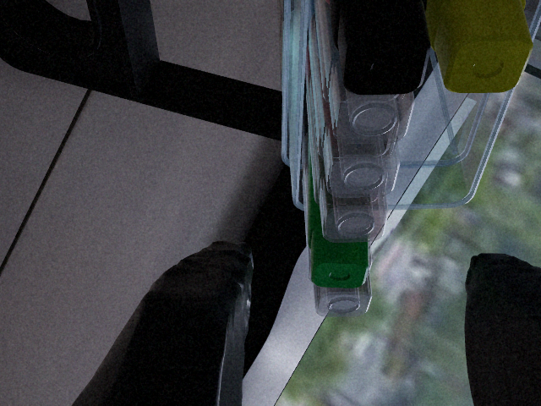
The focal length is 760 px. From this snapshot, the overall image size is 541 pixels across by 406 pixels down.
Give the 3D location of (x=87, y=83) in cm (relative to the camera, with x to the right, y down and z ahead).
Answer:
(-4.1, -2.7, 17.1)

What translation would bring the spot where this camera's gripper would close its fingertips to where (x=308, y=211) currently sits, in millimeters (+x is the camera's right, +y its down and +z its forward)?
(-5, -9, 20)

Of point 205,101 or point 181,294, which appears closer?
point 181,294

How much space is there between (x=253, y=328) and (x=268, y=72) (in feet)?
0.43

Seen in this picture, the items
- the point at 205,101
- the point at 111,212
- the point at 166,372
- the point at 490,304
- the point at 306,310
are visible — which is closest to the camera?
the point at 166,372

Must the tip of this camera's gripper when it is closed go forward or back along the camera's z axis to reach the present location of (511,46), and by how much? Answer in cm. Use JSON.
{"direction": "back", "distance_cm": 2.6}

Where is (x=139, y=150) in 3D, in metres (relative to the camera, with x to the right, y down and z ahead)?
(-0.044, -0.017, 0.254)

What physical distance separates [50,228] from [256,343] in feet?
0.52

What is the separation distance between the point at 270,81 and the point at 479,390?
0.747ft

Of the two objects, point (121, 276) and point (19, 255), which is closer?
point (19, 255)

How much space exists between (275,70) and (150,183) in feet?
0.24

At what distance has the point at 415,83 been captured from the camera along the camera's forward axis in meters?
0.08

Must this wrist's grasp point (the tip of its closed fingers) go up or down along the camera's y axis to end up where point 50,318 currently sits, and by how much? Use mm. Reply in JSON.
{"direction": "down", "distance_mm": 30}

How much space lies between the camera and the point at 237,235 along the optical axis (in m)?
0.36

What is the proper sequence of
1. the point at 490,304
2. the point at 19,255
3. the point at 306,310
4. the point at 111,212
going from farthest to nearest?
the point at 306,310 → the point at 111,212 → the point at 19,255 → the point at 490,304

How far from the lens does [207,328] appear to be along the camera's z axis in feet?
0.24

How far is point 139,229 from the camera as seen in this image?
28.3 centimetres

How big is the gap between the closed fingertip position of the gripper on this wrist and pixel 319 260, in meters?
0.01

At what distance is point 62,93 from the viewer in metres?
0.21

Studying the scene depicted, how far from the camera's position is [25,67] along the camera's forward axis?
17.4 cm

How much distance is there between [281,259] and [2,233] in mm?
162

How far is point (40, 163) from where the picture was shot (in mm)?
216

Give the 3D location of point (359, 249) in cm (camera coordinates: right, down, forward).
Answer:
(1.4, 0.7, 11.7)

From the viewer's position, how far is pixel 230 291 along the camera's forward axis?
0.271 ft

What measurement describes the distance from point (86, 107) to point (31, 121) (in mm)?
20

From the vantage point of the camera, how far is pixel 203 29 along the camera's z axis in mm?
247

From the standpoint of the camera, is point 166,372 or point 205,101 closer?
point 166,372
